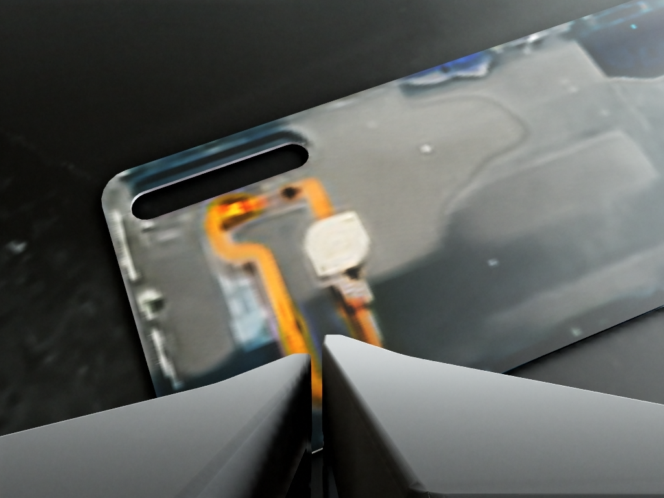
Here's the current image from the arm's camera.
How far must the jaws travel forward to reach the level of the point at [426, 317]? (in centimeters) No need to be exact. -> 4 cm
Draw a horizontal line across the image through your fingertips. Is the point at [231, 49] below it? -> no
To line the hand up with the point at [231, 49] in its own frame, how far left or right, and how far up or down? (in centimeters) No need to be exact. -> left by 2 cm, up by 4 cm
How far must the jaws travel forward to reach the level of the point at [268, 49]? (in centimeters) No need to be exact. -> 9 cm
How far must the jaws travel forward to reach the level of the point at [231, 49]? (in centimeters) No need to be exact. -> 9 cm
